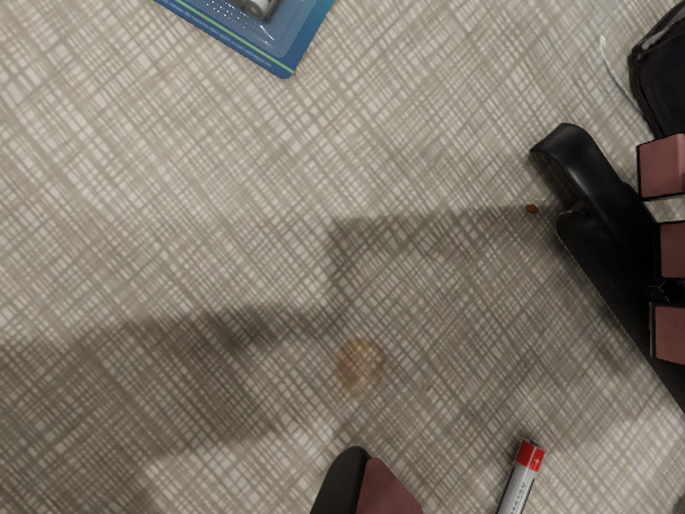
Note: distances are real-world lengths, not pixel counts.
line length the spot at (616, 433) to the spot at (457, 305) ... 11.4cm
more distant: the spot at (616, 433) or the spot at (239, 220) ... The spot at (616, 433)
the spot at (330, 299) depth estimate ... 17.3cm
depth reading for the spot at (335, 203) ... 17.4cm
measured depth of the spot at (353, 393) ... 17.5cm
